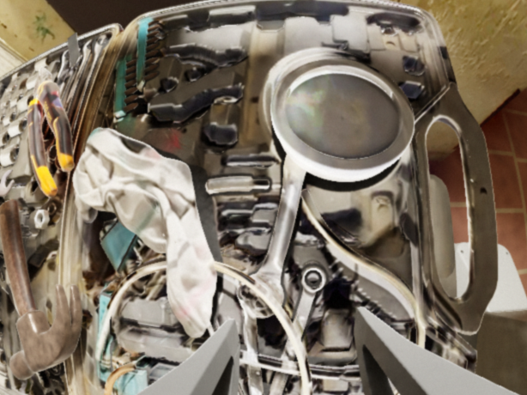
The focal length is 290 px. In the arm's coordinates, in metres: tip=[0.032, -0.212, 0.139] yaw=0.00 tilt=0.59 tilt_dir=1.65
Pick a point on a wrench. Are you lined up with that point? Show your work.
Wrench: at (301, 324)
Spot straight below the gripper: (300, 302)
Gap right in the picture: about 0.000 m
Gap up in the picture: about -0.016 m
Picture right, in the arm's axes = (cos(yaw), sin(yaw)) = (cos(0.00), sin(0.00)) = (1.000, 0.000)
Picture up, in the arm's axes = (-sin(yaw), cos(yaw)) = (0.000, 1.000)
Move = gap right * picture right + gap up * picture up = 0.000 * (1.000, 0.000) + (-0.016) * (0.000, 1.000) = (0.000, -0.016) m
New position = tip + move = (0.032, -0.212) + (0.000, -0.016) = (0.032, -0.228) m
Length of the move = sqrt(0.000^2 + (-0.016)^2) = 0.016 m
Lined up (within 0.02 m)? 0.016 < 0.02, so yes
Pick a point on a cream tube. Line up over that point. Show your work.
Cream tube: at (276, 306)
Spot straight below the gripper: (300, 302)
Gap right in the picture: about -0.015 m
Gap up in the picture: about -0.001 m
Picture right, in the arm's axes = (cos(yaw), sin(yaw)) = (cos(0.00), sin(0.00)) = (1.000, 0.000)
Picture up, in the arm's axes = (-sin(yaw), cos(yaw)) = (0.000, 1.000)
Move = gap right * picture right + gap up * picture up = -0.015 * (1.000, 0.000) + (-0.001) * (0.000, 1.000) = (-0.015, -0.001) m
New position = tip + move = (0.032, -0.212) + (-0.015, -0.001) = (0.017, -0.213) m
Length of the move = sqrt((-0.015)^2 + (-0.001)^2) = 0.015 m
Lined up before moving (within 0.02 m)? 0.015 < 0.02, so yes
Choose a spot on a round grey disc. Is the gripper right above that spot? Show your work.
Round grey disc: at (355, 100)
Spot straight below the gripper: (300, 302)
Gap right in the picture: about 0.048 m
Gap up in the picture: about 0.143 m
Picture right, in the arm's axes = (cos(yaw), sin(yaw)) = (cos(0.00), sin(0.00)) = (1.000, 0.000)
Picture up, in the arm's axes = (-sin(yaw), cos(yaw)) = (0.000, 1.000)
Move = gap right * picture right + gap up * picture up = 0.048 * (1.000, 0.000) + 0.143 * (0.000, 1.000) = (0.048, 0.143) m
New position = tip + move = (0.032, -0.212) + (0.048, 0.143) = (0.080, -0.069) m
Length of the move = sqrt(0.048^2 + 0.143^2) = 0.151 m
Lined up (within 0.02 m)? 0.151 >= 0.02, so no
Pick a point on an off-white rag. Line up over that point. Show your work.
Off-white rag: at (106, 162)
Spot straight below the gripper: (300, 302)
Gap right in the picture: about -0.131 m
Gap up in the picture: about 0.098 m
Picture right, in the arm's axes = (cos(yaw), sin(yaw)) = (cos(0.00), sin(0.00)) = (1.000, 0.000)
Picture up, in the arm's axes = (-sin(yaw), cos(yaw)) = (0.000, 1.000)
Move = gap right * picture right + gap up * picture up = -0.131 * (1.000, 0.000) + 0.098 * (0.000, 1.000) = (-0.131, 0.098) m
New position = tip + move = (0.032, -0.212) + (-0.131, 0.098) = (-0.099, -0.114) m
Length of the move = sqrt((-0.131)^2 + 0.098^2) = 0.164 m
Lined up before moving (within 0.02 m)? 0.164 >= 0.02, so no
